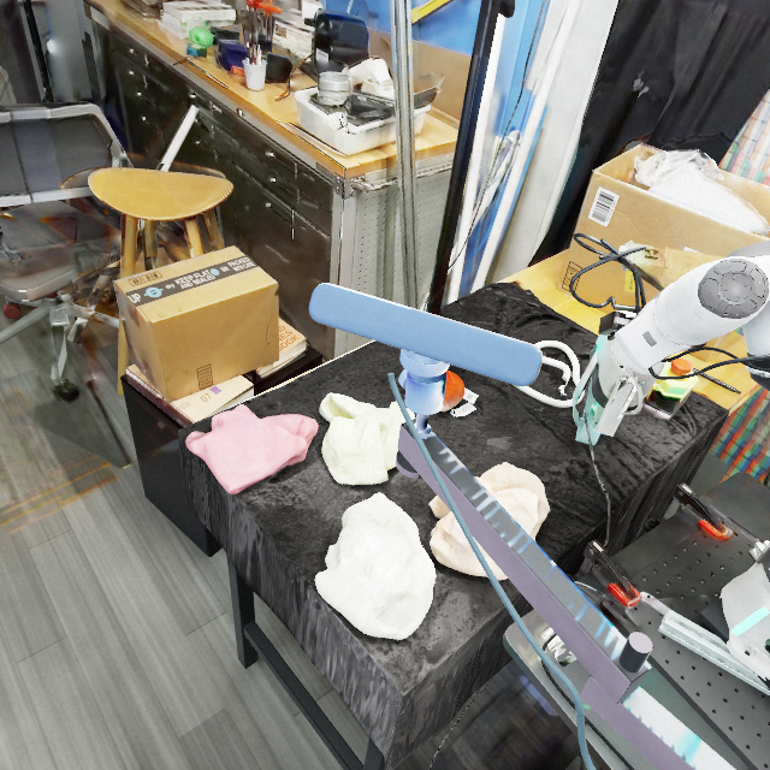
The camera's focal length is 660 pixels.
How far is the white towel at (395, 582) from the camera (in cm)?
94.2
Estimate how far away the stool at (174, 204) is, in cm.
195.2
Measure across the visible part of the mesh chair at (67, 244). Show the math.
Real size: about 100.9 cm
Edges: (67, 102), (67, 403)
Size in pixels = 403 - 102 = 301 px
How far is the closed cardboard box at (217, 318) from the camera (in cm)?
169.4
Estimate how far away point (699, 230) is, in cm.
135.2
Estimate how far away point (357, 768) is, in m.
1.403
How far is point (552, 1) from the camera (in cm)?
192.9
